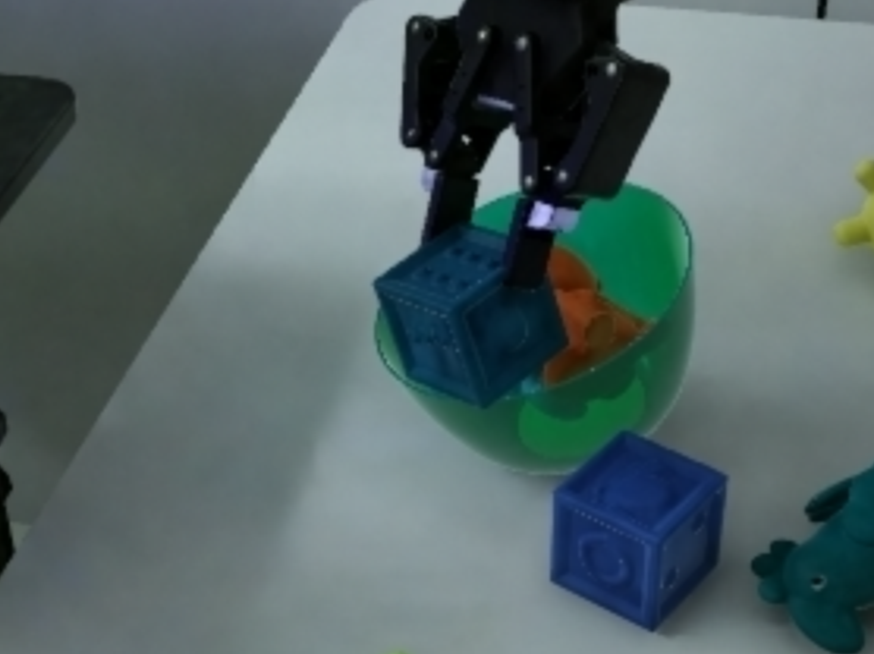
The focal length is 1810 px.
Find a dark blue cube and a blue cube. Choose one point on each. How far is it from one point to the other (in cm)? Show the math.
Dark blue cube: at (473, 363), depth ≈ 76.3 cm
Blue cube: at (661, 551), depth ≈ 74.6 cm
Gap in the image plane ≈ 10.9 cm
Depth gap = 76.3 - 74.6 = 1.7 cm
Straight-line distance = √(gap in the image plane² + depth gap²) = √(10.9² + 1.7²) = 11.0 cm
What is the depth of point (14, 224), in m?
1.56
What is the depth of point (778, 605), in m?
0.78
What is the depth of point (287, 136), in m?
1.14
